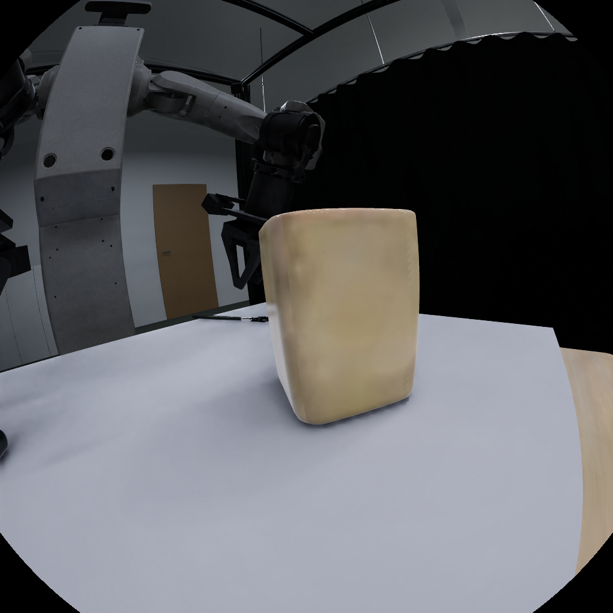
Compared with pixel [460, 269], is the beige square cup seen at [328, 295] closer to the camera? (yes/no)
Yes
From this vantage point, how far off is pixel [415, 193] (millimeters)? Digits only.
1178
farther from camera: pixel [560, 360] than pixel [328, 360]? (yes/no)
Yes
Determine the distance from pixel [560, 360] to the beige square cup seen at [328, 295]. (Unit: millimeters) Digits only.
207
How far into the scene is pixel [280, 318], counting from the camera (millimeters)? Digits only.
122
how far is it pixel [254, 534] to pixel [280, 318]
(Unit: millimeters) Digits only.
94
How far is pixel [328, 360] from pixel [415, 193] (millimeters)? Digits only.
1337
